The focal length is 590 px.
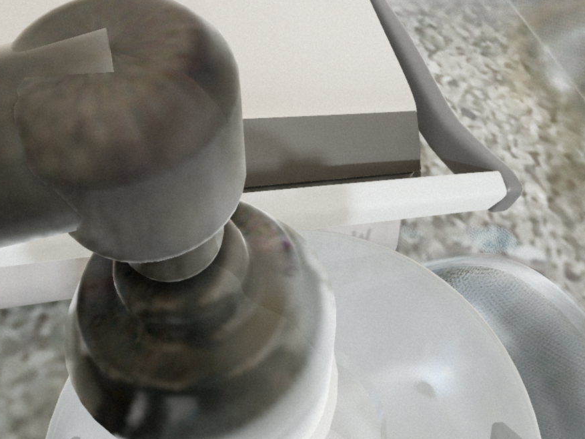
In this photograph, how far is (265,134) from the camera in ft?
0.984

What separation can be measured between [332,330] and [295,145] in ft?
0.818

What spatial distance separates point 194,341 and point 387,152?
0.283 m

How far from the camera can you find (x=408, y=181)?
0.271 m

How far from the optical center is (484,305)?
44.0cm

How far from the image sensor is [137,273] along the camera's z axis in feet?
0.166

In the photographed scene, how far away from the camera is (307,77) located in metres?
0.318

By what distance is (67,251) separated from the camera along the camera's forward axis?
0.222 m

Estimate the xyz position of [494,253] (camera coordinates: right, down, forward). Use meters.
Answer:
(0.137, 0.023, 0.399)

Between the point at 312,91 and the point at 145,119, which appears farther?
the point at 312,91

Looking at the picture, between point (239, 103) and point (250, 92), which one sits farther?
point (250, 92)

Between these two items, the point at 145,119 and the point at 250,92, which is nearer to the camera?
the point at 145,119

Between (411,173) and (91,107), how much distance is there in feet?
1.054

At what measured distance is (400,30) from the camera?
360 mm

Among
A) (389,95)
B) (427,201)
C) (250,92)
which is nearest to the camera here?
(427,201)

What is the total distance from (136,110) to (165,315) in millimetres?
23

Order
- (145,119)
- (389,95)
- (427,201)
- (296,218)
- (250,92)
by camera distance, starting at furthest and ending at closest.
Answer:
(389,95) > (250,92) > (427,201) > (296,218) > (145,119)

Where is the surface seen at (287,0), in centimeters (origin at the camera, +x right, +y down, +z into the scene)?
(-0.3, -12.8, 34.5)

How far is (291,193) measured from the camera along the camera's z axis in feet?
0.822

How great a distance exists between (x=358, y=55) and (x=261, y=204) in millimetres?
138

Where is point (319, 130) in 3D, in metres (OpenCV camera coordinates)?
(0.014, -0.047, 0.311)

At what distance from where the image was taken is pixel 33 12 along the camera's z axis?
0.953 feet
